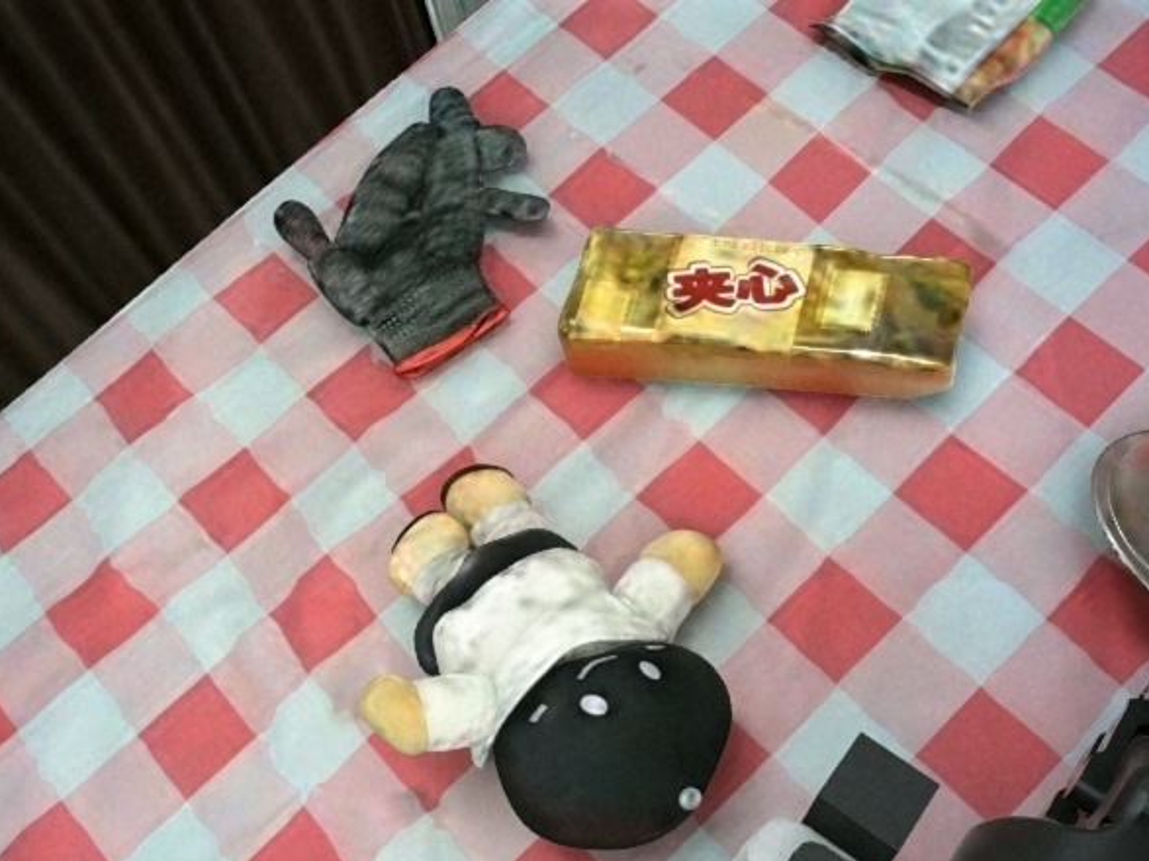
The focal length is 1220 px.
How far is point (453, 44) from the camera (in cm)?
67.9
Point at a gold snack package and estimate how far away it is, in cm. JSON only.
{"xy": [919, 316], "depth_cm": 51.9}
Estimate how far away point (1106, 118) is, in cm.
59.5
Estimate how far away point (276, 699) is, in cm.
54.1
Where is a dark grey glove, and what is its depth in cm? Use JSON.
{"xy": [419, 314], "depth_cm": 59.4}
